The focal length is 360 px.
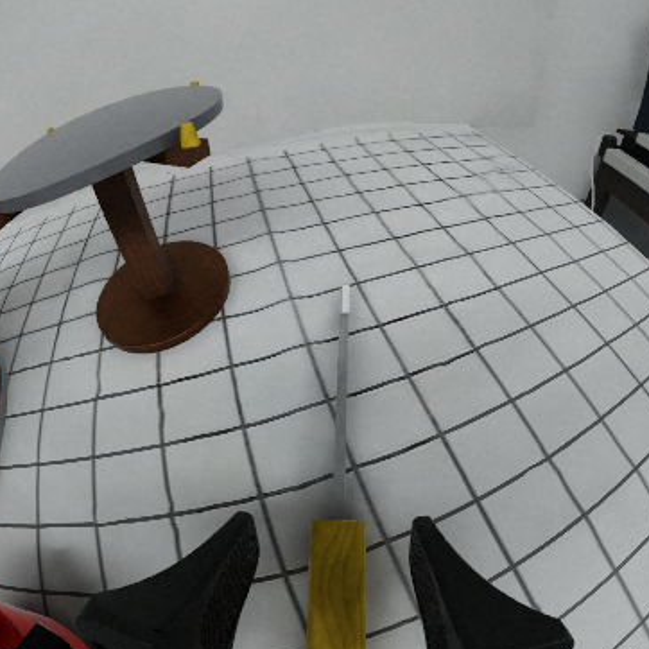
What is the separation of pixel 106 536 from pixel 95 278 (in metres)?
0.212

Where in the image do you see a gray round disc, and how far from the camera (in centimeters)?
[122,128], 13.8 centimeters

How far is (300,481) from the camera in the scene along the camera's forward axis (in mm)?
161

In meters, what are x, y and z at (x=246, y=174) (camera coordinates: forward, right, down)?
(0.364, -0.089, -0.163)

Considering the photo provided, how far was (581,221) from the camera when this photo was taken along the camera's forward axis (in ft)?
0.946

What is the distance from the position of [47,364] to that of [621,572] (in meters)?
0.378

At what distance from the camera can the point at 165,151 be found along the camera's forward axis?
0.420 feet

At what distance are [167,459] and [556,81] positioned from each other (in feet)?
2.405

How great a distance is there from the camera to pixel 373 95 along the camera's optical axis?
1.311 feet

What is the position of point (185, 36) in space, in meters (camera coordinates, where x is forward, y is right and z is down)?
(0.284, -0.167, -0.313)

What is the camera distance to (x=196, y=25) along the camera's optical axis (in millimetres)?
278

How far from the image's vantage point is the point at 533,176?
1.154 feet

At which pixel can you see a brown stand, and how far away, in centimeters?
[164,305], 23.1 centimeters

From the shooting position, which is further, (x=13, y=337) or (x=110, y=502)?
(x=13, y=337)

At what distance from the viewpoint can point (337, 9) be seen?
0.983 ft

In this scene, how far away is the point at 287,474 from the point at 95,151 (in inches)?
6.80

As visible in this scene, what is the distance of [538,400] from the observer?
0.176m

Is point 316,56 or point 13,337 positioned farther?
point 316,56
